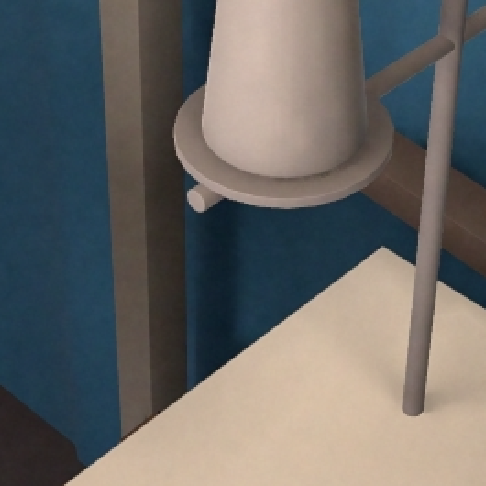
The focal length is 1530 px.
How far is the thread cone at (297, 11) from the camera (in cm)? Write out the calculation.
Real span: about 5.4 cm
Opposite edges: (216, 11), (358, 11)
Apparent span = 358 - 216 = 142 px
Depth = focal length * real span / apparent span = 1530 * 5.4 / 142 = 58.2 cm
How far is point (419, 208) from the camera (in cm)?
106.8
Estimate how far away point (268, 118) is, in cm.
58.8
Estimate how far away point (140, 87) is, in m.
1.10
